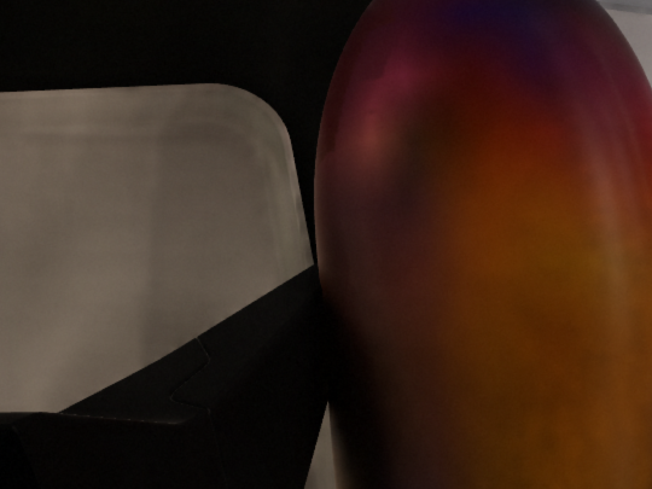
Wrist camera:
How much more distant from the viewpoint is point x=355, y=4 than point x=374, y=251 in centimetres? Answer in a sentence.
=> Point x=355, y=4 sits deeper in the scene than point x=374, y=251, by 22.9 centimetres.
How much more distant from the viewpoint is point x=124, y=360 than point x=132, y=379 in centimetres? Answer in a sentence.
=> Point x=124, y=360 sits deeper in the scene than point x=132, y=379, by 17.6 centimetres.
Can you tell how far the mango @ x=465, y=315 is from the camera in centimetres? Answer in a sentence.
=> Along the camera's viewing axis, the mango @ x=465, y=315 is 7.8 centimetres out.
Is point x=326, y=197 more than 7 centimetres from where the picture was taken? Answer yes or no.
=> Yes.
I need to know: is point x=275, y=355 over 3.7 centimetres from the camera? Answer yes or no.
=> Yes.
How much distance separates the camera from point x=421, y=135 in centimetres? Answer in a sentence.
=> The distance between the camera and point x=421, y=135 comes out to 8.6 centimetres.
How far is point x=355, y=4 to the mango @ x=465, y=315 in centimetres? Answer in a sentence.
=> As the crow flies, point x=355, y=4 to the mango @ x=465, y=315 is 27.0 centimetres.
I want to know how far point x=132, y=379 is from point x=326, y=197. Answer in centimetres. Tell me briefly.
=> Point x=132, y=379 and point x=326, y=197 are 3.7 centimetres apart.
